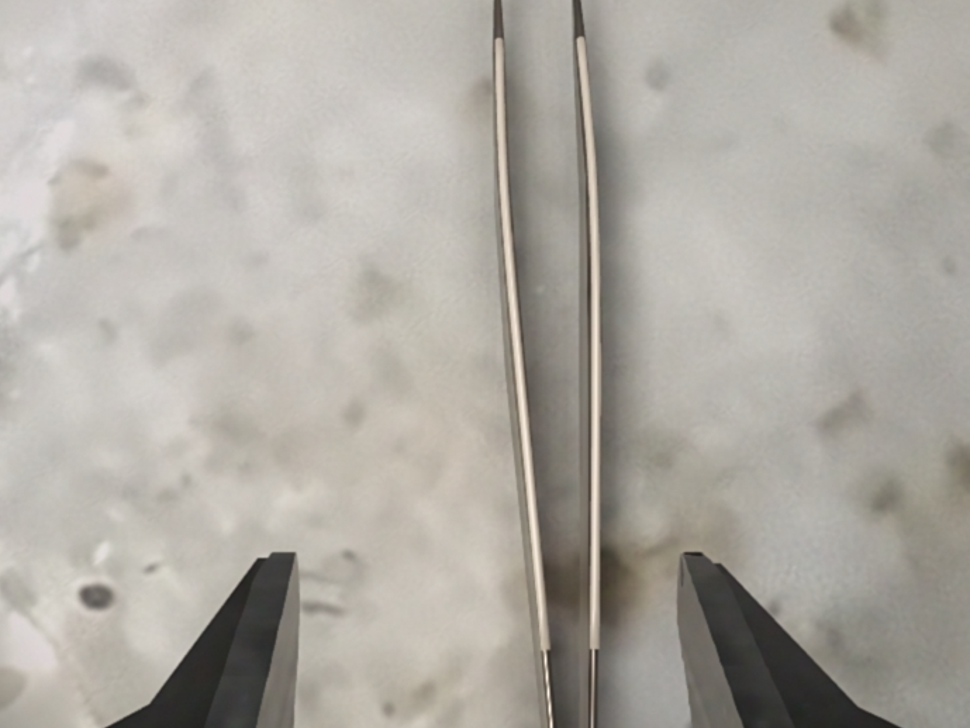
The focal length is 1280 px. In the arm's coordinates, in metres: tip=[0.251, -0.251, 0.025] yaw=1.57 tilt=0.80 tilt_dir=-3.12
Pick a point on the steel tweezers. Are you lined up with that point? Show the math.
Steel tweezers: pixel (584, 155)
Where the gripper would land if lowered straight down: (476, 639)
Offset right in the image ~ 0.015 m
Offset up in the image ~ 0.066 m
Image right, in the arm's axes = (cos(yaw), sin(yaw)) = (cos(1.57), sin(1.57)) = (0.001, 1.000)
Image up, in the arm's axes = (-sin(yaw), cos(yaw)) = (-1.000, 0.001)
Move = offset right * image right + offset up * image up = 0.015 * (0.001, 1.000) + 0.066 * (-1.000, 0.001) = (-0.066, 0.015) m
New position = tip + move = (0.251, -0.251) + (-0.066, 0.015) = (0.185, -0.236) m
Length of the move = sqrt((-0.066)**2 + 0.015**2) = 0.068 m
Lined up (within 0.02 m)? 0.068 >= 0.02, so no
